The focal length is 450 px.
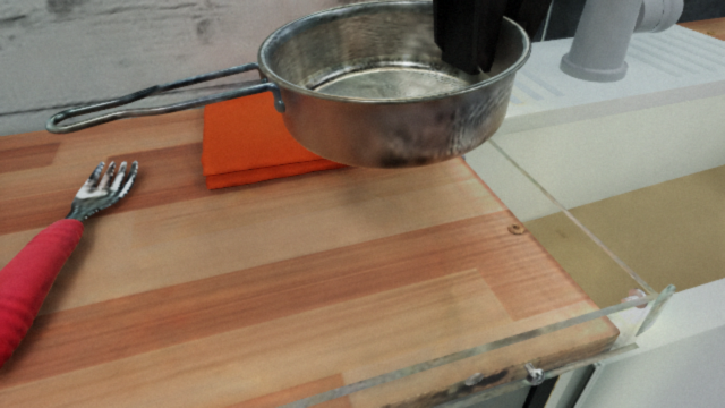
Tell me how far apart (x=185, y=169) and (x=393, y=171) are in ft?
0.388

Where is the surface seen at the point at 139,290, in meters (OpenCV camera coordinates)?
(-0.092, 0.036, 0.183)

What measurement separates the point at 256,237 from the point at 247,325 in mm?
50

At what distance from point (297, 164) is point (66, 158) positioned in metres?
0.140

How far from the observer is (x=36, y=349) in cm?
16.2

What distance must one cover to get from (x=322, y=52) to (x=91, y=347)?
0.484ft

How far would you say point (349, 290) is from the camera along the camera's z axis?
0.597ft

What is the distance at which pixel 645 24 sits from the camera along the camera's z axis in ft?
1.078

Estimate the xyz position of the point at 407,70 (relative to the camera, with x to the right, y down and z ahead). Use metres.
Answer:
(0.021, -0.061, 0.205)

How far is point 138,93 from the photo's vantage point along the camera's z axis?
14.2 centimetres

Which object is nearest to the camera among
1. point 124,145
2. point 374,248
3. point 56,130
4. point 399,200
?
point 56,130

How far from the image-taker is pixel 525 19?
170mm

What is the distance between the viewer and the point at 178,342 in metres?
0.164

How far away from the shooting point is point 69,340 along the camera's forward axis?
0.165 m

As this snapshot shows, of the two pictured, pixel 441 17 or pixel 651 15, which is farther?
pixel 651 15

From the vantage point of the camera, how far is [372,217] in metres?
0.218

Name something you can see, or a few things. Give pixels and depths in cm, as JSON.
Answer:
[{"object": "silver pan", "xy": [341, 77], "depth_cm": 20.3}, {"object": "fork", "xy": [27, 281], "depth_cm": 16.7}, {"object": "tap lever", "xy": [672, 10], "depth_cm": 32.7}]

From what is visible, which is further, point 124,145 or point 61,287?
point 124,145
